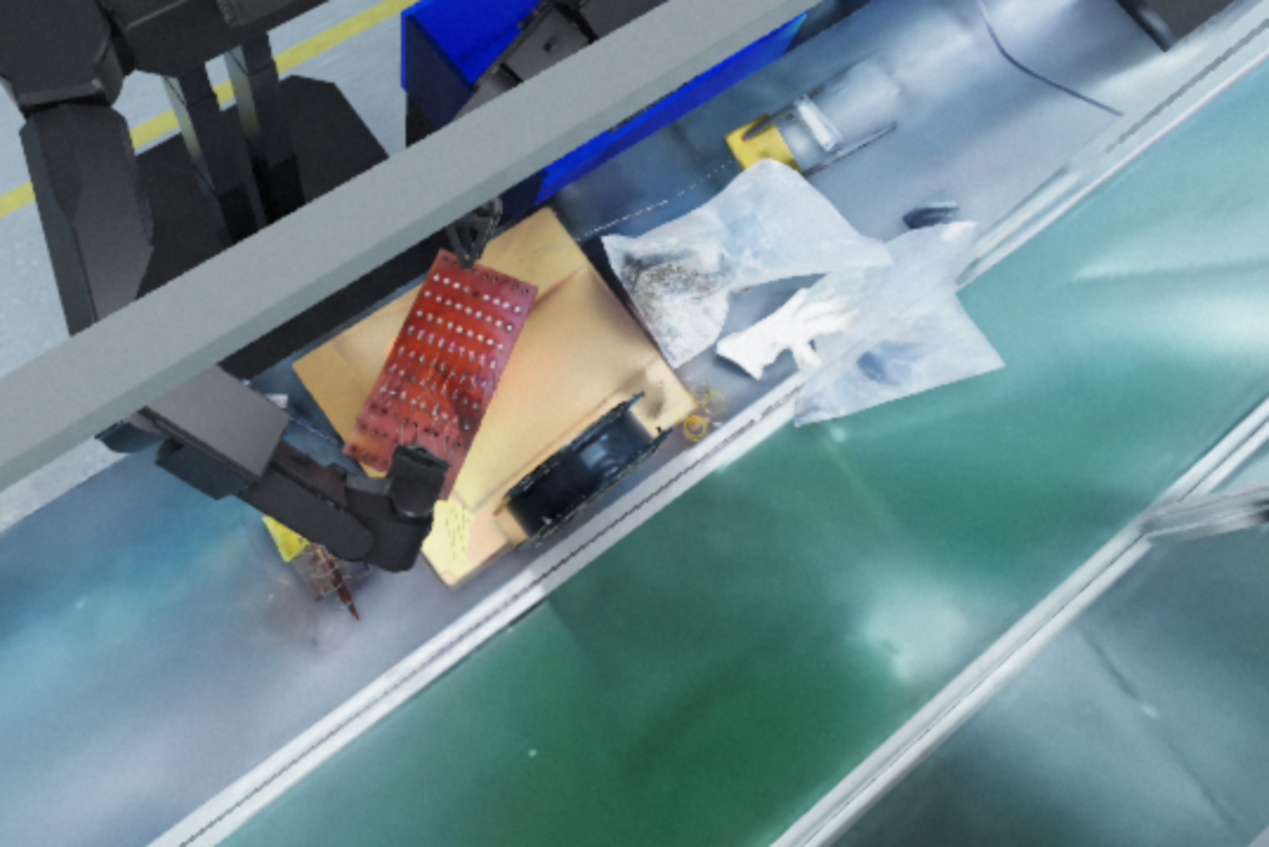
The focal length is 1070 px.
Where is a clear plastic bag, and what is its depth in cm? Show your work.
Pixel: (685, 260)
Edge pixels: (635, 304), (833, 207)
Size in pixels = sqrt((833 - 635)^2 + (304 - 207)^2) = 220 px
Actual size ≈ 31.7 cm
Distance from the camera = focal length * actual size / size in pixels = 1070 * 31.7 / 220 = 154.2 cm
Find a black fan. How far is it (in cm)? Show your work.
Pixel: (569, 477)
Edge pixels: (516, 523), (641, 423)
Size in pixels = sqrt((641 - 516)^2 + (523 - 423)^2) = 160 px
Actual size ≈ 19.5 cm
Distance from the camera = focal length * actual size / size in pixels = 1070 * 19.5 / 160 = 130.4 cm
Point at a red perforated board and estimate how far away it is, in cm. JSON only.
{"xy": [446, 348], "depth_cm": 143.6}
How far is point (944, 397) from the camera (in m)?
1.584
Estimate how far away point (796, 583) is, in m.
1.460
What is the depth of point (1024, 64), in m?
1.799
